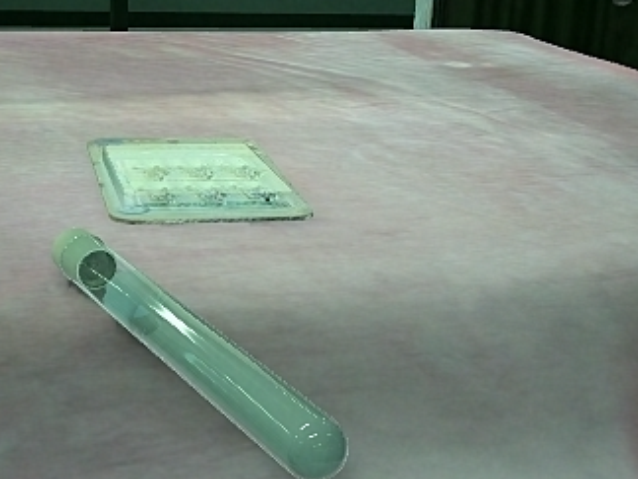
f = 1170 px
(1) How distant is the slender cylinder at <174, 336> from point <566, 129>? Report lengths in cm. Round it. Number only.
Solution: 52
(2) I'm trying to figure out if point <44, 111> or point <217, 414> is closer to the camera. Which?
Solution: point <217, 414>
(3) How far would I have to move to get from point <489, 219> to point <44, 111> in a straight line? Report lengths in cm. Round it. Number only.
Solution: 35
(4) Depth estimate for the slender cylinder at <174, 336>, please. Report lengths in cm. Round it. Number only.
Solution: 41
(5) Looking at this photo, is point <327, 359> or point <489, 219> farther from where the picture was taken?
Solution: point <489, 219>
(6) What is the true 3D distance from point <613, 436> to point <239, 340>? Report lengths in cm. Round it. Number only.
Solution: 15
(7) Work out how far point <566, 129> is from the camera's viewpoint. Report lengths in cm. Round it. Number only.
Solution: 86
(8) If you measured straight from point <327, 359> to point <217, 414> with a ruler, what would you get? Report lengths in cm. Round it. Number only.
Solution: 6
